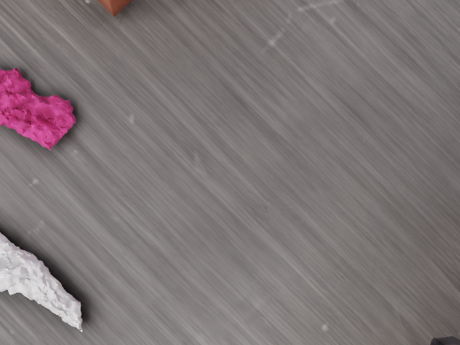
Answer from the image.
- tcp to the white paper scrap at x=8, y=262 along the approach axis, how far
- 189 millimeters
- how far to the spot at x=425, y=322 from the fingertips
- 320 millimeters
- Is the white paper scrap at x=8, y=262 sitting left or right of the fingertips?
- left
